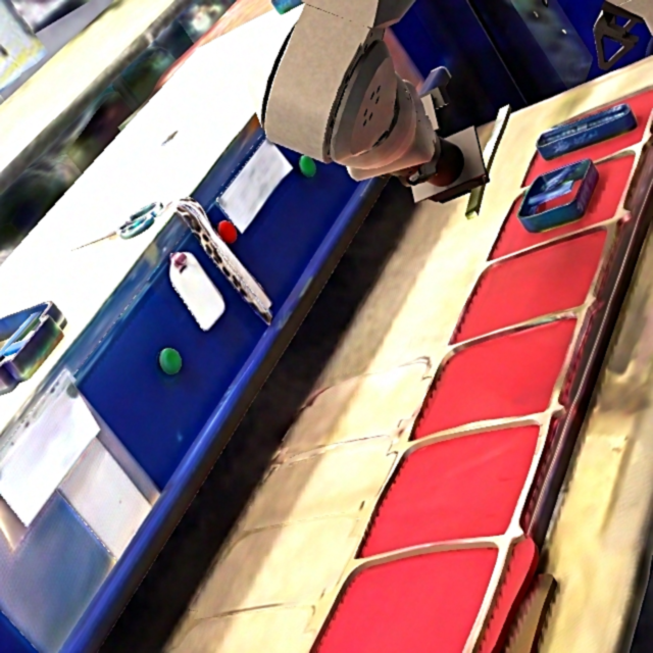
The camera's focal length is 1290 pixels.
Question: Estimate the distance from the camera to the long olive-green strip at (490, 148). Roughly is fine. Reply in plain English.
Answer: I'd estimate 6 ft.

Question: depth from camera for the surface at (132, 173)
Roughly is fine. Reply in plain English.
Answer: The depth is 7 ft.

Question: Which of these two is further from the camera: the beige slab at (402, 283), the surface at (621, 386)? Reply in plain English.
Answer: The beige slab at (402, 283) is the farther one.

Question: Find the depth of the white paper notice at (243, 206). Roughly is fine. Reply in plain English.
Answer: Approximately 6 ft.

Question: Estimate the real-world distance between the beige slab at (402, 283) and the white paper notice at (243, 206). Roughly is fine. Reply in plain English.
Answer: It's about 1 ft.

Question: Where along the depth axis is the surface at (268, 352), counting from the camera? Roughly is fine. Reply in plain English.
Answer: Around 6 ft.

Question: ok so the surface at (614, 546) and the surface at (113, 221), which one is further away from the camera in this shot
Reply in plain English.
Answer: That would be the surface at (113, 221).

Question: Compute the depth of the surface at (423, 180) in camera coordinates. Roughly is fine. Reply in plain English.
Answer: 5 ft, roughly.

